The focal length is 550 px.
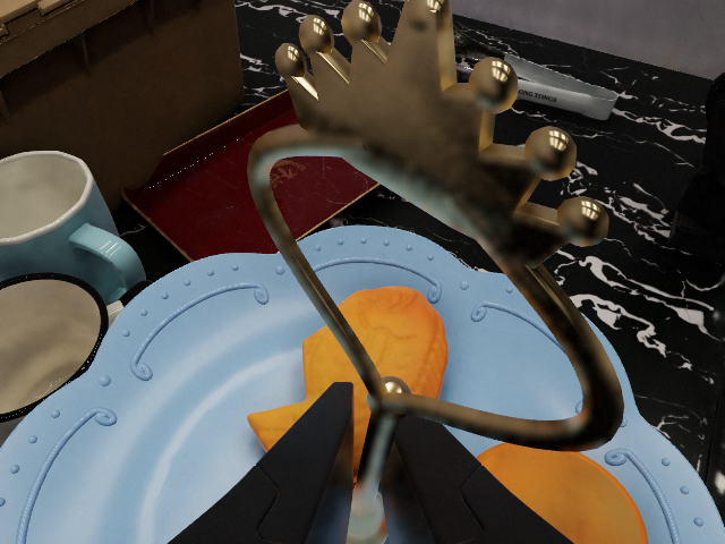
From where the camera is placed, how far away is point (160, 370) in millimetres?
141

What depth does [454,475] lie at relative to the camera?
73 millimetres

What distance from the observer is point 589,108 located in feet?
1.812

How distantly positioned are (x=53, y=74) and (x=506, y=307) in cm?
35.7

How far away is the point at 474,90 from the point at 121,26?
17.36 inches

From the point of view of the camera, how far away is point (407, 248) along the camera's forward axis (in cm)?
16.1

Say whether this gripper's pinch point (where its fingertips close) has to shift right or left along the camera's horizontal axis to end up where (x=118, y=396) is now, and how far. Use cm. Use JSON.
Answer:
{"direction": "left", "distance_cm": 6.0}

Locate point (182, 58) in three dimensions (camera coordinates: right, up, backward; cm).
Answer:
(-15.2, 18.1, -46.6)

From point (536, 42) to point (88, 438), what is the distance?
0.674 m

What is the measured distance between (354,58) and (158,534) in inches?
4.69

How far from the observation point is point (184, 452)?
133mm

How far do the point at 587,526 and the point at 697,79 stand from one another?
25.35 inches

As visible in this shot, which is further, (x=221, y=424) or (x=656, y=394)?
(x=656, y=394)

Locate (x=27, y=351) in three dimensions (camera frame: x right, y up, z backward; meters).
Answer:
(-0.207, -0.049, -0.340)

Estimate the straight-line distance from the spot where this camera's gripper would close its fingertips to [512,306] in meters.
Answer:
0.063

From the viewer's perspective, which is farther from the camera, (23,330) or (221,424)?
(23,330)

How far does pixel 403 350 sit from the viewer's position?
133mm

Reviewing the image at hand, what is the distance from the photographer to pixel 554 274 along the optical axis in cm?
43.3

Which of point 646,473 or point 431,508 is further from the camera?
point 646,473

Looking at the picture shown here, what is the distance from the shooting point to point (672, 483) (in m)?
0.127

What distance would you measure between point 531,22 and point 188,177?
47.3 centimetres

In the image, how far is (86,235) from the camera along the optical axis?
0.322 m

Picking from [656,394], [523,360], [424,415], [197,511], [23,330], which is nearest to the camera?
[424,415]

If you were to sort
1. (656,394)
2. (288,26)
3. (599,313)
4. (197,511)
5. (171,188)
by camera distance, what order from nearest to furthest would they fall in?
(197,511) < (656,394) < (599,313) < (171,188) < (288,26)

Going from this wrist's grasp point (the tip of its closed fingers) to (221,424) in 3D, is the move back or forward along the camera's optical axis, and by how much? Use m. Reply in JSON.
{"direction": "forward", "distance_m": 0.026}

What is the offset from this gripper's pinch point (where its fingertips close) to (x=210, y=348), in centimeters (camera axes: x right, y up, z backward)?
(-4.1, 0.7, -3.6)

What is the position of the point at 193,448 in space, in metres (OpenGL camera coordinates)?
(-0.041, -0.043, -0.134)
